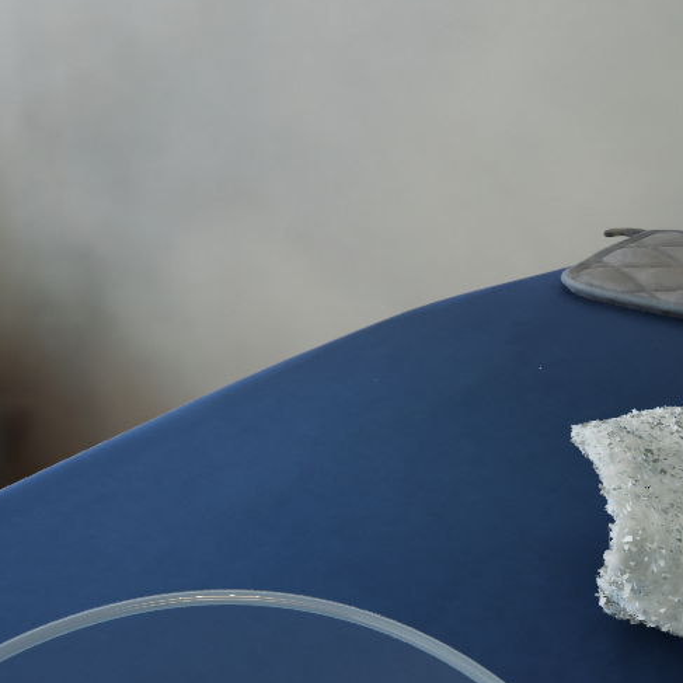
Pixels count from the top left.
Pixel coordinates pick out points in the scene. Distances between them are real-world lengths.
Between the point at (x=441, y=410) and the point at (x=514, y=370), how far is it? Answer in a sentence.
They're about 0.064 m apart.

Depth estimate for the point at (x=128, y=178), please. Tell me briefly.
Maybe 1.243 m.

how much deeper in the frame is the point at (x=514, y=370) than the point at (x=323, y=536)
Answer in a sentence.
The point at (x=514, y=370) is farther by 0.140 m.

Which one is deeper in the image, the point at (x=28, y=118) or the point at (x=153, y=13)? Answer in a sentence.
The point at (x=28, y=118) is farther.

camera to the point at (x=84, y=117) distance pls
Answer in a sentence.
The point at (x=84, y=117) sits about 1.258 m away.

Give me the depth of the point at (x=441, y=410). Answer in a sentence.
I'd say 0.365 m.

